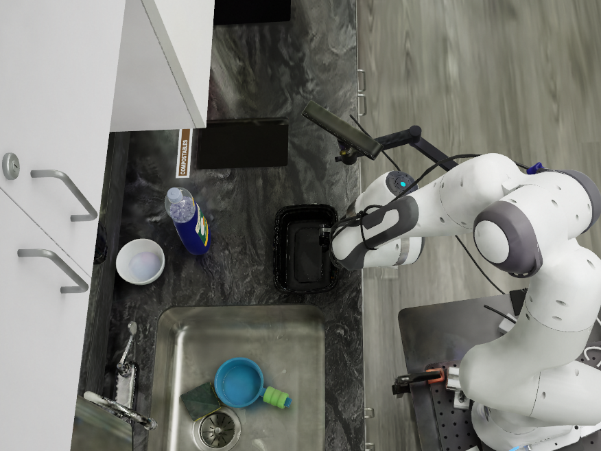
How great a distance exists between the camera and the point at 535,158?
9.513 feet

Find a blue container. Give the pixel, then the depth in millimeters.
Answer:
(246, 388), 1925 millimeters

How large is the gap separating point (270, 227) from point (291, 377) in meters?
0.37

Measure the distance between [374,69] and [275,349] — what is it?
5.007 feet

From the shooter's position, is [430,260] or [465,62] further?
[465,62]

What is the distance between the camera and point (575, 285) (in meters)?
1.15

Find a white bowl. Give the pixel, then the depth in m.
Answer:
[138,253], 1.924 m

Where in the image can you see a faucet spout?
(145, 421)

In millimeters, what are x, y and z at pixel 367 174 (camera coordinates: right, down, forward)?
(249, -189, 2941)

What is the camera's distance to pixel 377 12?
3232mm

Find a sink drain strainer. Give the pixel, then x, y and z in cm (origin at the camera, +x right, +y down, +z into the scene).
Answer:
(215, 430), at (-20.4, 49.3, 190.3)

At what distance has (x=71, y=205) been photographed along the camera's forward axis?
0.84m

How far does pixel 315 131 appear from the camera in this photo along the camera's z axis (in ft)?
6.65

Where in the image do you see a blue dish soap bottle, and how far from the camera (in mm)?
[186, 213], 1724 mm

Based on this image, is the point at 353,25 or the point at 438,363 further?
the point at 353,25

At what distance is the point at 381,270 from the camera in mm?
2786

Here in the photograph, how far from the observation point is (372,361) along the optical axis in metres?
2.66

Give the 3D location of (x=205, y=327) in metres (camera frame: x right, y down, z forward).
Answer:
(-0.240, 0.258, 1.992)

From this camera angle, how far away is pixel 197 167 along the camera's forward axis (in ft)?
6.69

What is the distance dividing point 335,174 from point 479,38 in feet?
4.75

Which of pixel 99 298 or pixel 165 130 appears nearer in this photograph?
pixel 99 298

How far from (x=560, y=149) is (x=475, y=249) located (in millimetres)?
512
